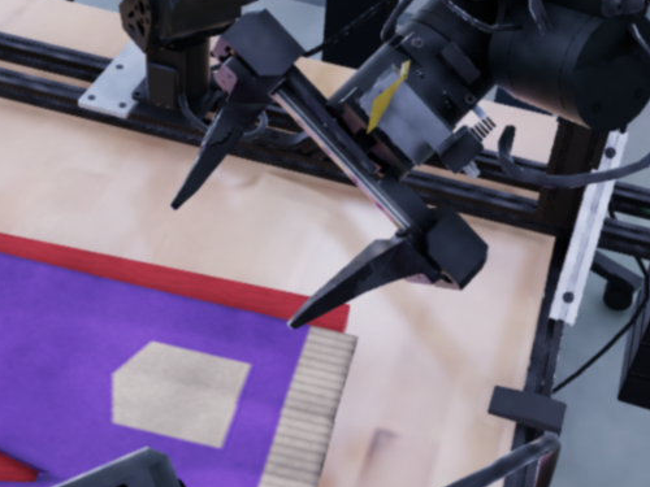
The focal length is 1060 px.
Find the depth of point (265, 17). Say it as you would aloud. fifty-two centimetres
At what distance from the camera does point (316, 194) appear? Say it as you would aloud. ninety-two centimetres
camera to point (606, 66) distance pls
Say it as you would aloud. forty-eight centimetres
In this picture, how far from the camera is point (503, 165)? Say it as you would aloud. forty-seven centimetres
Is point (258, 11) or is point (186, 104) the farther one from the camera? point (186, 104)
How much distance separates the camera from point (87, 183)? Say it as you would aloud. ninety-one centimetres
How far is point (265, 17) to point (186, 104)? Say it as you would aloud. forty-one centimetres
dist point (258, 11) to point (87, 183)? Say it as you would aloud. forty-three centimetres
